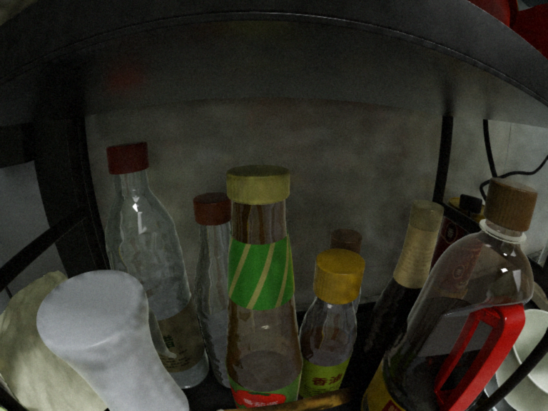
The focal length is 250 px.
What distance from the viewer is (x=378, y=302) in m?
0.218

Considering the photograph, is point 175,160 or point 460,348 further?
point 175,160

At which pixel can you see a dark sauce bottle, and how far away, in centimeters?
[484,304], 8.6 centimeters

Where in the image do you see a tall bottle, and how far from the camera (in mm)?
(274, 326), 123 mm

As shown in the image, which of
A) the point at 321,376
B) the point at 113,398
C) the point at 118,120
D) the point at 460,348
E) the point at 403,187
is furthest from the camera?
the point at 403,187

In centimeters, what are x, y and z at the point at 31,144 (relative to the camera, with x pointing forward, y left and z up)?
(17.6, 27.2, 6.8)

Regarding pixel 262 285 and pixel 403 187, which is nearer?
pixel 262 285

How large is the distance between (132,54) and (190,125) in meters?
0.169

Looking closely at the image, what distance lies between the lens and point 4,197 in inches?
7.88

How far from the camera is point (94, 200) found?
22.0 centimetres

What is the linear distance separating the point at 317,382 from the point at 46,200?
0.347 meters

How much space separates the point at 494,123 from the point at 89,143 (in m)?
0.494

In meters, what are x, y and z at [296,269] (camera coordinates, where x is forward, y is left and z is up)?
(0.276, -0.026, -0.073)

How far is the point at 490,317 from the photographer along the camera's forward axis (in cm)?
8.5

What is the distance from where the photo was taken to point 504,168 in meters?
0.257

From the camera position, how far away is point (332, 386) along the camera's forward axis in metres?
0.175

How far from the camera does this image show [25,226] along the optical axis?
0.721 feet

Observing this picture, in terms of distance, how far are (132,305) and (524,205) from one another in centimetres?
18.4

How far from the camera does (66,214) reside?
216mm
